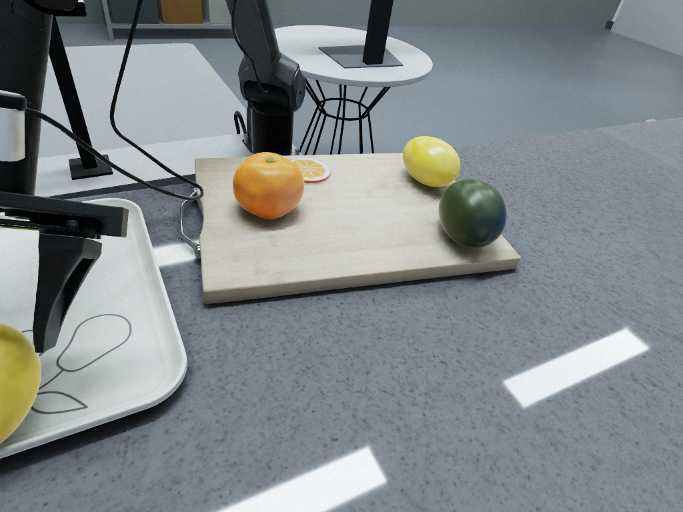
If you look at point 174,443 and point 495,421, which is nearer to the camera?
point 174,443

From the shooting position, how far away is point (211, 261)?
0.408 m

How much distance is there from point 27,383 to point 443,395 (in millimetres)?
281

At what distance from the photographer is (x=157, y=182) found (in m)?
0.714

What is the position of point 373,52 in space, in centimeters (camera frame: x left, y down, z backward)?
(-10.1, -63.4, -138.9)

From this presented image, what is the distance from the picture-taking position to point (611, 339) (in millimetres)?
416

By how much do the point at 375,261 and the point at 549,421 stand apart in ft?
0.653

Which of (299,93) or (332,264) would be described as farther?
(299,93)

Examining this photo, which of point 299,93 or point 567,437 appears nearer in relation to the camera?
point 567,437

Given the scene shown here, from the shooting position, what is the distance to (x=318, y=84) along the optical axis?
5.518 feet

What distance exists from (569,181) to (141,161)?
2.217ft

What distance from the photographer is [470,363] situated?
14.75 inches

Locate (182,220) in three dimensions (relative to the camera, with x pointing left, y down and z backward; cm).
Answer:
(16.3, -3.7, -45.8)

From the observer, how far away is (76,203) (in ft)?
0.857

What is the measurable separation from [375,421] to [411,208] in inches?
10.50

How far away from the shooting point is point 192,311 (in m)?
0.382

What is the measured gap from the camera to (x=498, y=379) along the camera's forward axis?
36.5cm
